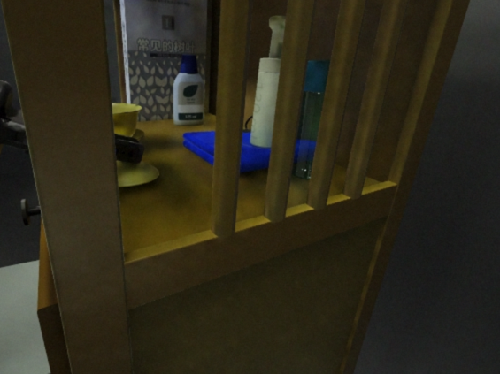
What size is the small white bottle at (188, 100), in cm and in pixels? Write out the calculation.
Real size ≈ 10.2 cm
Opposite edges: (188, 73), (188, 125)
Size in the image = 125 - 73 = 52 px
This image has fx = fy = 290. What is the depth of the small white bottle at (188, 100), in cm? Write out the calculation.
Depth = focal length * real size / size in the image = 290 * 10.2 / 52 = 56.9 cm
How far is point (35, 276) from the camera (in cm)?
111.6
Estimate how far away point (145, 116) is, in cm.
61.3
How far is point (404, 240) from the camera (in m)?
0.741
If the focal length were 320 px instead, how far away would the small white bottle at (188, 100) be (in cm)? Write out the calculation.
Depth = focal length * real size / size in the image = 320 * 10.2 / 52 = 62.8 cm
